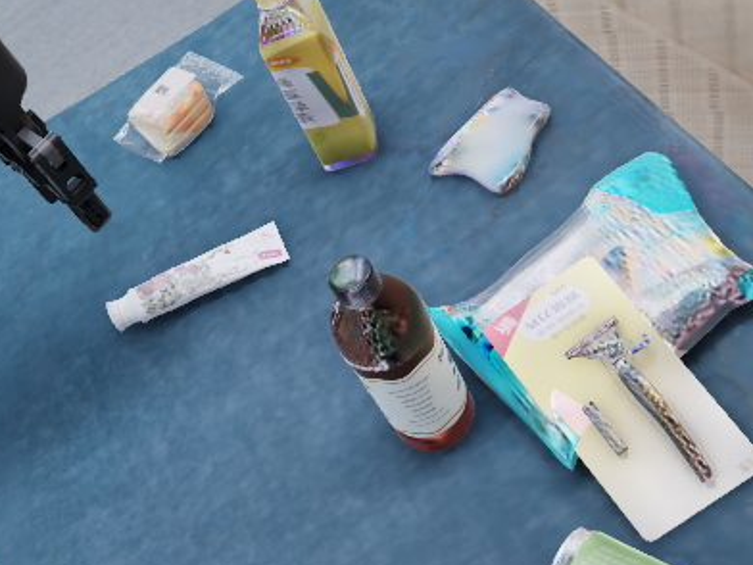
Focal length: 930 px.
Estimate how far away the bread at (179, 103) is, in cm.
107.0
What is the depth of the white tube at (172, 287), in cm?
88.5
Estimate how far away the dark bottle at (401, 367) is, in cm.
64.1
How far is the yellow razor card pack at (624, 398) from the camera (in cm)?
61.8
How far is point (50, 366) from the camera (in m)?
0.934
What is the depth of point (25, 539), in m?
0.824
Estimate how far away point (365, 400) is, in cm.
75.8
